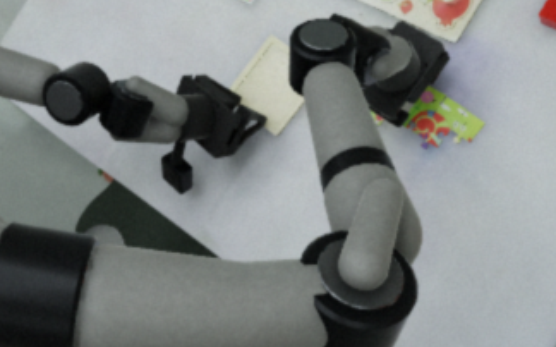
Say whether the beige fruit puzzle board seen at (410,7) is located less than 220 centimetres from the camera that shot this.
yes

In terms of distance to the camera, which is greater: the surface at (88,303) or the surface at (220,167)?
surface at (220,167)

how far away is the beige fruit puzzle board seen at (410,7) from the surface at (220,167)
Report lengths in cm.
32.8

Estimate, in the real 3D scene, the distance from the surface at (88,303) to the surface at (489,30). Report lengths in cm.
67.0

